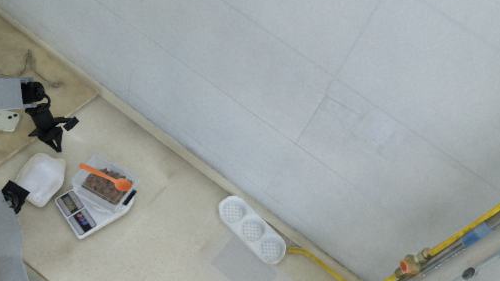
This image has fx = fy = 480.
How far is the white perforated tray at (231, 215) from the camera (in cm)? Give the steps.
Real span ≈ 28.2 cm
Opposite edges: (222, 200), (282, 258)
Span in the image = √((282 − 222)² + (258 − 200)²) = 83 px
Distance from the camera = focal length × real span / span in the image = 480 × 28.2 / 83 = 163.1 cm
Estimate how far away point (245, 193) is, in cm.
164.8
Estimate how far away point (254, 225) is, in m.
1.637
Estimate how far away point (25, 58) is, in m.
1.753
